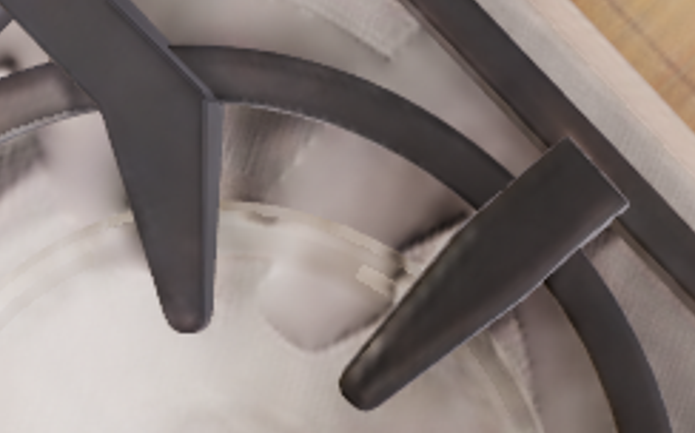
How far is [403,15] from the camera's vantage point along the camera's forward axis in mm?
182

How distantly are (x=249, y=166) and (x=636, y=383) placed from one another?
0.179 feet

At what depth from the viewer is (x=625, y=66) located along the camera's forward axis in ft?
0.61

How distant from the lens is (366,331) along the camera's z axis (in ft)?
0.58

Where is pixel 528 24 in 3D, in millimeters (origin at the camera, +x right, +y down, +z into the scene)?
(22, -24, 181)

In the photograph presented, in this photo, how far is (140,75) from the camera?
0.17m

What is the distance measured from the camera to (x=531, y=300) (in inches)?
7.16

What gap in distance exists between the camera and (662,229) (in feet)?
0.56

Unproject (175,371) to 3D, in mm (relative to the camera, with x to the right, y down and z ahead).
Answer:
(-21, 19, 178)

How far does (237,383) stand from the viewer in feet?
0.58

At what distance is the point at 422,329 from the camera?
0.16 metres

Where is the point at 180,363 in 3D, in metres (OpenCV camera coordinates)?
(-0.020, 0.018, 0.178)

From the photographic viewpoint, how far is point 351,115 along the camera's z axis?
16.8cm
